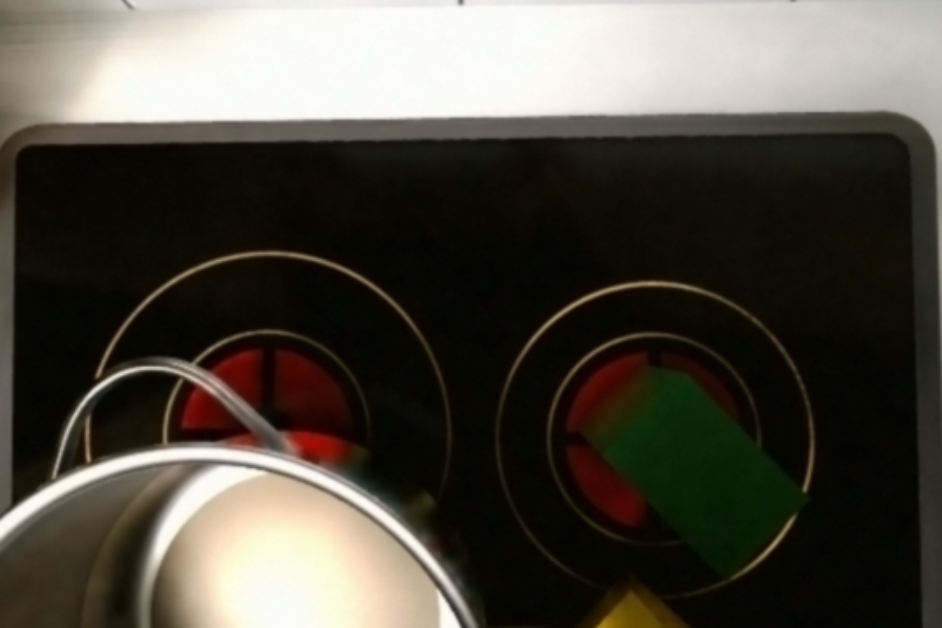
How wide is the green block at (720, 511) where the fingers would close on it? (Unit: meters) 0.026 meters
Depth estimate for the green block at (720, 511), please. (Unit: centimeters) 11.4 centimeters
